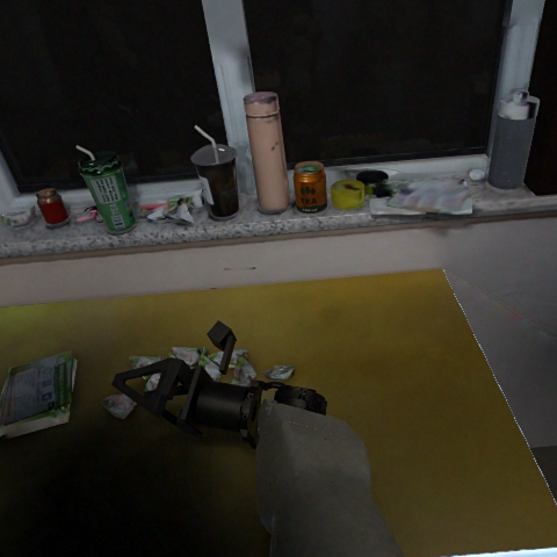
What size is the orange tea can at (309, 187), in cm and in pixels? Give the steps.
True span: about 10.6 cm
Edges: (308, 161), (311, 213)
Apparent span = sqrt((311 - 308)^2 + (213 - 161)^2) = 52 px
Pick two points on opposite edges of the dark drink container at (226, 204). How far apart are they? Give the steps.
True span: about 6.8 cm
Edges: (204, 192), (237, 186)
Apparent span = sqrt((237 - 204)^2 + (192 - 186)^2) = 34 px
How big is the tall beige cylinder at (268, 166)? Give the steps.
True span: about 19.3 cm
Edges: (262, 114), (274, 209)
Apparent span = sqrt((274 - 262)^2 + (209 - 114)^2) = 96 px
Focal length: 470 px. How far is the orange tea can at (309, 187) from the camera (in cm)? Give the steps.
Distance from the camera = focal length * true span / apparent span = 470 * 10.6 / 52 = 95.8 cm
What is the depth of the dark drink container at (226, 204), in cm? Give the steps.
Distance from the camera = focal length * true span / apparent span = 470 * 6.8 / 34 = 94.0 cm
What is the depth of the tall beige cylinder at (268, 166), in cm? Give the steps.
Distance from the camera = focal length * true span / apparent span = 470 * 19.3 / 96 = 94.5 cm
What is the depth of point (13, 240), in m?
0.96
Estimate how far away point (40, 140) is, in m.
1.01
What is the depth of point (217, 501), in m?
0.66
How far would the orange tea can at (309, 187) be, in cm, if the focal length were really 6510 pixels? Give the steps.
Distance from the camera = focal length * true span / apparent span = 6510 * 10.6 / 52 = 1327.0 cm
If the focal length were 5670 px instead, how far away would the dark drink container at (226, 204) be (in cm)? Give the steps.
Distance from the camera = focal length * true span / apparent span = 5670 * 6.8 / 34 = 1134.0 cm
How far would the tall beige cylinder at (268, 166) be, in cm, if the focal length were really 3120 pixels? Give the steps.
Distance from the camera = focal length * true span / apparent span = 3120 * 19.3 / 96 = 627.2 cm
